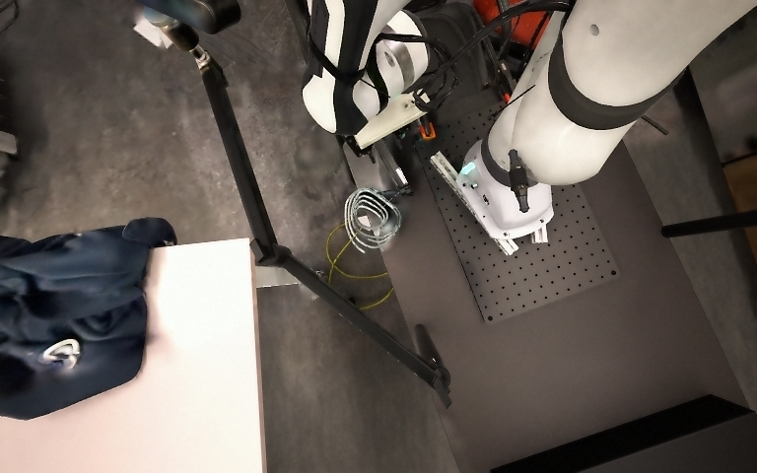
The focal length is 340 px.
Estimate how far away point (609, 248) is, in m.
0.736
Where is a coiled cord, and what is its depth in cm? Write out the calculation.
Pixel: (384, 221)
Edge pixels: (346, 201), (390, 239)
Apparent size = √((390 − 346)² + (239 − 201)²) = 58 px
Physical size ≈ 13.9 cm
Distance = focal length × physical size ÷ apparent size = 340 × 13.9 ÷ 58 = 81.5 cm
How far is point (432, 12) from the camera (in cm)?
116.9
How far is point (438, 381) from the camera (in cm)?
34.3
